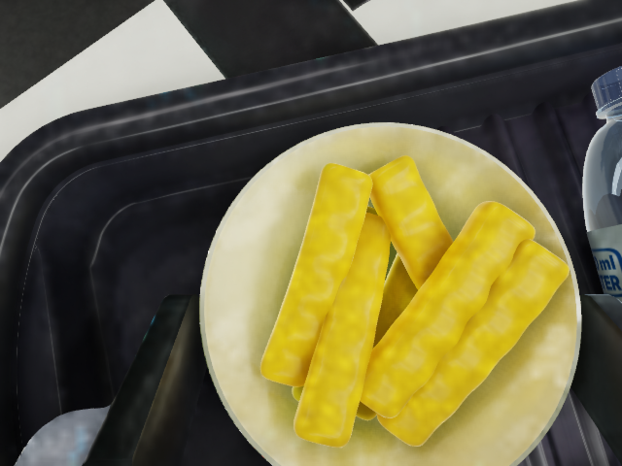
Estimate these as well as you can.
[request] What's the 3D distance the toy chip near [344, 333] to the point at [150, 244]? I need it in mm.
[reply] Approximately 72 mm.
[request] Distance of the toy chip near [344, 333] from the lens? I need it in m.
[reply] The camera is 0.084 m from the toy chip near [344, 333].
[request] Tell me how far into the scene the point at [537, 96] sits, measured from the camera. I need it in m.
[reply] I'd estimate 0.123 m.
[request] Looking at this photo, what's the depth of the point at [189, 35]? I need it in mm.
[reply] Depth: 135 mm.
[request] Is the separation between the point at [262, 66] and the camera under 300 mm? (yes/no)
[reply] Yes
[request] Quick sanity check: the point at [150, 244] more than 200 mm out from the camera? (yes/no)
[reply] No
